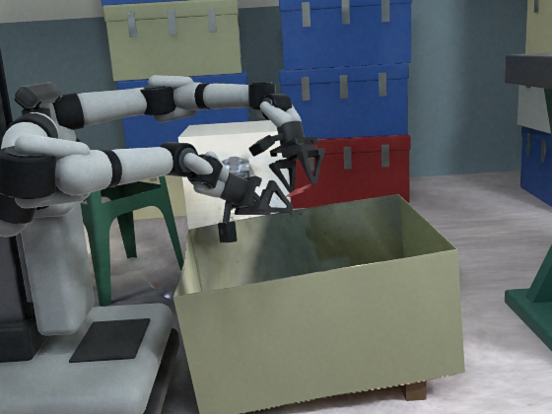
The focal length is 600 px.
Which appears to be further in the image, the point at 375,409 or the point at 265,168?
the point at 265,168

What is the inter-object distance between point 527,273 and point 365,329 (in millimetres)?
1097

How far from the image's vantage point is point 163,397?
4.627ft

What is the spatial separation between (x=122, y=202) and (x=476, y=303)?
4.213 ft

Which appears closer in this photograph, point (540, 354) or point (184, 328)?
point (184, 328)

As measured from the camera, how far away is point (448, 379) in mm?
1557

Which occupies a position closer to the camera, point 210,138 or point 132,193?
point 210,138

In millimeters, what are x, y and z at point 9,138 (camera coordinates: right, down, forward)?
(-449, -115, 1006)

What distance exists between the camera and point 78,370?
1.312m

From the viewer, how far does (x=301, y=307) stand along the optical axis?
4.449ft

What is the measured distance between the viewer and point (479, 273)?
223.8 cm

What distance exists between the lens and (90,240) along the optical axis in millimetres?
2130

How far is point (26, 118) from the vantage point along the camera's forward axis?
109.2 centimetres

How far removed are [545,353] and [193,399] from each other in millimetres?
969

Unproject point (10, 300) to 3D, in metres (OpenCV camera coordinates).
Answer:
(-0.603, 0.211, 1.356)

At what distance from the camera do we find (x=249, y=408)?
141.8 centimetres

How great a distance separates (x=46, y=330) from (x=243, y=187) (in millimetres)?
567
